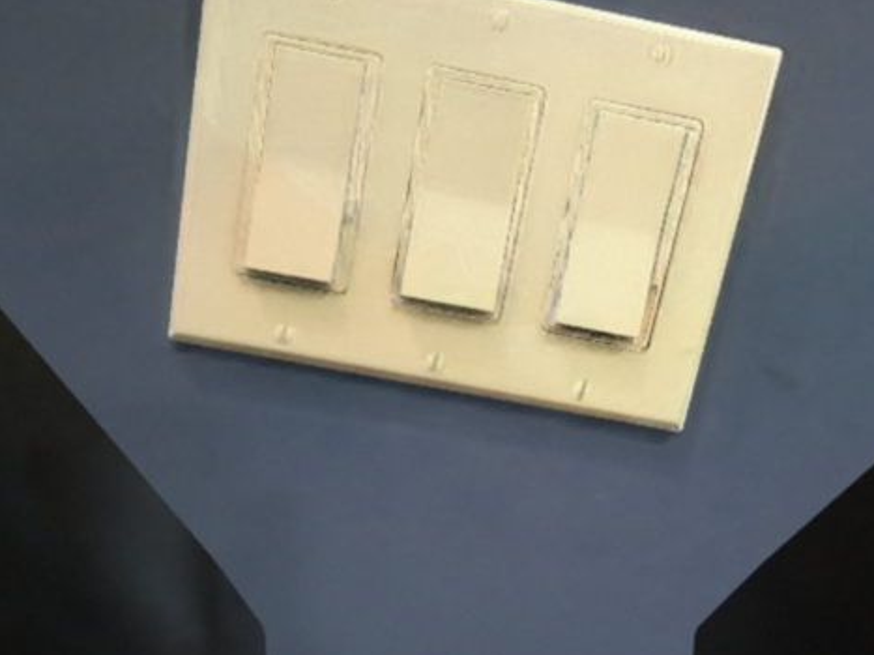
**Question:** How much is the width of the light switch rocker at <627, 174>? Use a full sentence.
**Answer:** In reality, the light switch rocker at <627, 174> is 2.6 centimetres wide.

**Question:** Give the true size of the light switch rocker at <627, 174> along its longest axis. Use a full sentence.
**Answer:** Physically, the light switch rocker at <627, 174> is about 6.0 centimetres in length.

